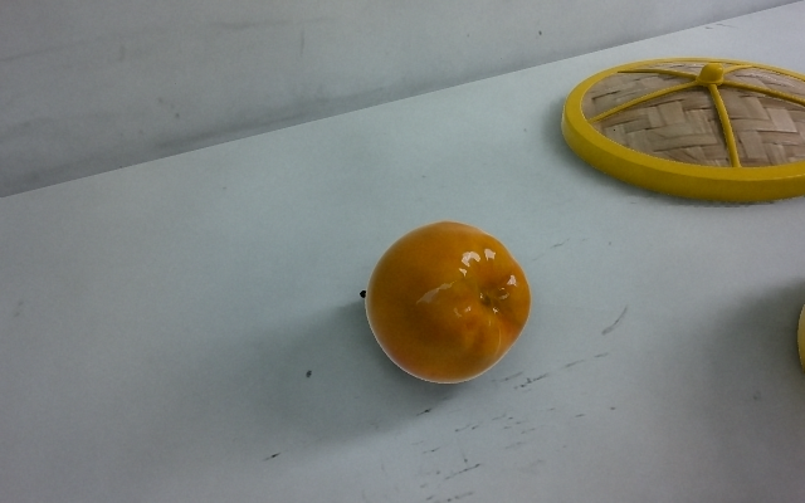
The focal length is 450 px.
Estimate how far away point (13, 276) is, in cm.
35.0
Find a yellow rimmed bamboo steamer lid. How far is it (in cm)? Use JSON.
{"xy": [644, 137], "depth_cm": 34.1}
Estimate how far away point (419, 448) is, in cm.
21.2
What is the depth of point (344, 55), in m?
0.459
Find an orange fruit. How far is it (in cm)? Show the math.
Pixel: (419, 299)
Edge pixels: (389, 358), (503, 245)
Span in pixels = sqrt((503 - 389)**2 + (358 - 245)**2) = 161 px
Actual span ~ 7.5 cm
Distance = focal length * actual span / span in pixels = 450 * 7.5 / 161 = 21.0 cm
